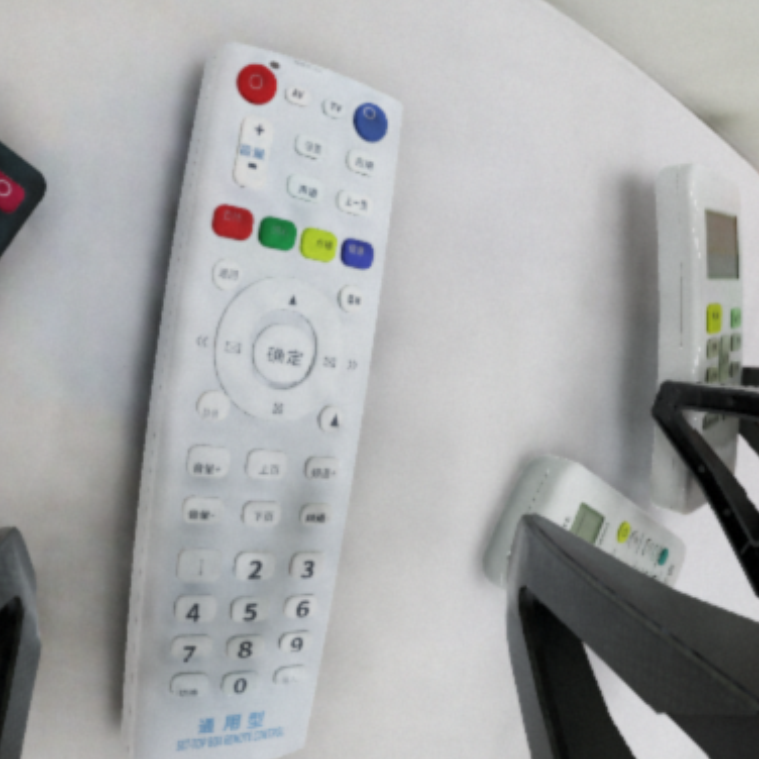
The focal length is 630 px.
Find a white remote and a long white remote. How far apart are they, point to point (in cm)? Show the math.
White remote: at (691, 293), depth ~ 18.8 cm
Long white remote: at (208, 491), depth ~ 13.2 cm
Difference in the image plane ~ 16.4 cm
Depth difference = 18.8 - 13.2 = 5.6 cm
Total distance = sqrt(difference in the image plane**2 + depth difference**2) = sqrt(16.4**2 + 5.6**2) = 17.3 cm
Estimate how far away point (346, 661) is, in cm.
18.1
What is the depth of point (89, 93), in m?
0.132
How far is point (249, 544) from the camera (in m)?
0.137
